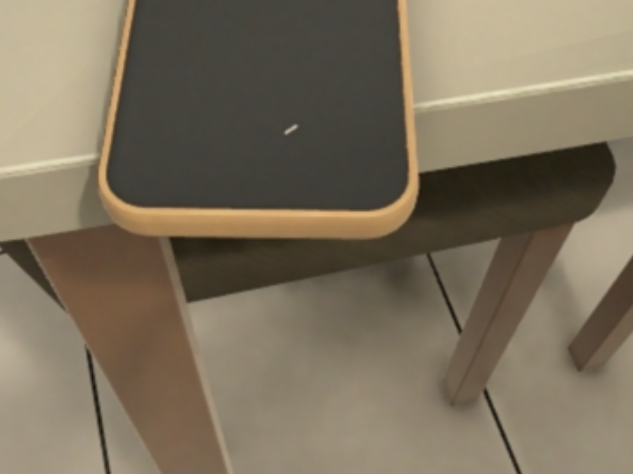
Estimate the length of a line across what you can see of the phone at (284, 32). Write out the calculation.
Physical size ≈ 7.4 cm
Edge pixels: (121, 32), (406, 32)
Size in pixels = 406 - 121 = 285 px
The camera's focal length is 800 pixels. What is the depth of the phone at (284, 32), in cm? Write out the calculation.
Depth = focal length * physical size / size in pixels = 800 * 7.4 / 285 = 20.8 cm
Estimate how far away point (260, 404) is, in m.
0.951
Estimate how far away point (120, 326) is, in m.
0.371
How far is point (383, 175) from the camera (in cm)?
18.8
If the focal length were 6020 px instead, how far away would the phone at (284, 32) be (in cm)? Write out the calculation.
Depth = focal length * physical size / size in pixels = 6020 * 7.4 / 285 = 156.3 cm
